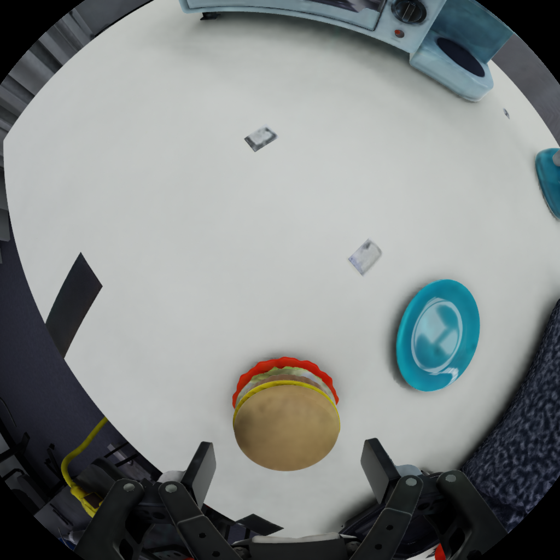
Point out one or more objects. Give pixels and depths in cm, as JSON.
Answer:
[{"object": "yellow cord", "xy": [90, 435], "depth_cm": 25.5}, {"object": "toy burger", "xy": [287, 433], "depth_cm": 11.1}, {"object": "small blue plate", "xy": [440, 354], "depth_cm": 16.9}]

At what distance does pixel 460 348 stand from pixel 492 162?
0.754 ft

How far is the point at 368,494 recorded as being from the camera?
0.170m

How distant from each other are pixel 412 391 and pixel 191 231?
9.33 inches

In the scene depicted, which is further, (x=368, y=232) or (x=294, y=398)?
(x=368, y=232)

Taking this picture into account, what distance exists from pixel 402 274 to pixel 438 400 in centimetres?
13.5

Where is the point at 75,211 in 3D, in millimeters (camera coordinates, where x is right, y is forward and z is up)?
(-219, 178, 74)

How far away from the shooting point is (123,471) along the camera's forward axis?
3.026 ft

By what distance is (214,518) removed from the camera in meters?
0.197

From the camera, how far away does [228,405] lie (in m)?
0.173

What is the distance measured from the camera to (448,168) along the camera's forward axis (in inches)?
7.06

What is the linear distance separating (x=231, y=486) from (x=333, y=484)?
0.103 meters

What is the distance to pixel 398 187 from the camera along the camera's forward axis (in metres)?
0.178

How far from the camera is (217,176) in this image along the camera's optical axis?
17.8 cm

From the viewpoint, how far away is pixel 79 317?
0.174 metres

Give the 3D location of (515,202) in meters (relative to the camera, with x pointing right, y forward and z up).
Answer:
(0.300, 0.179, 0.098)

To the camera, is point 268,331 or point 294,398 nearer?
point 294,398

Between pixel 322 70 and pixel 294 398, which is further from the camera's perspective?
pixel 322 70
